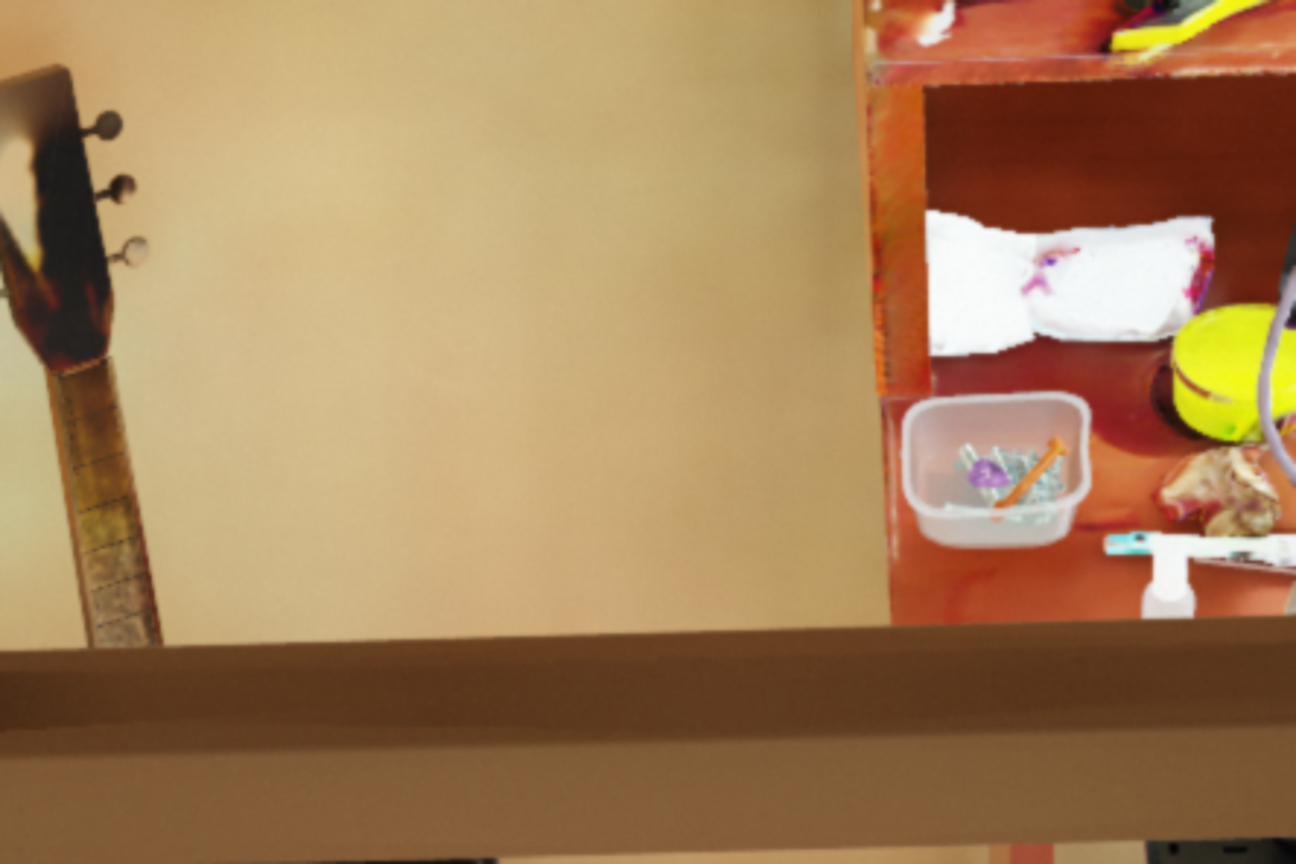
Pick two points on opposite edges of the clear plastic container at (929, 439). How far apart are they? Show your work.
Real size ≈ 11.6 cm
Edge pixels: (902, 469), (1090, 469)
Size in the image = 1090 - 902 = 188 px
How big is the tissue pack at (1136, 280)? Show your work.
Real size ≈ 12.0 cm
Edge pixels: (1019, 280), (1207, 280)
Size in the image = 1207 - 1019 = 188 px
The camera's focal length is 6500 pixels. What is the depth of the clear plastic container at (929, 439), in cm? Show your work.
Distance = focal length · real size / size in the image = 6500 · 11.6 / 188 = 401.1 cm
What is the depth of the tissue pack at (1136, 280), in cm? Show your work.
Distance = focal length · real size / size in the image = 6500 · 12.0 / 188 = 414.9 cm
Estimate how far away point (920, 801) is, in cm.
215.9
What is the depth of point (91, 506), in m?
4.454
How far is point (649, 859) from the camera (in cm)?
495.7
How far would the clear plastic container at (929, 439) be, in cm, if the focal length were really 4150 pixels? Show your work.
Distance = focal length · real size / size in the image = 4150 · 11.6 / 188 = 256.1 cm
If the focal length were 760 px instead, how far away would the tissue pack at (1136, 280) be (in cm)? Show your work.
Distance = focal length · real size / size in the image = 760 · 12.0 / 188 = 48.5 cm
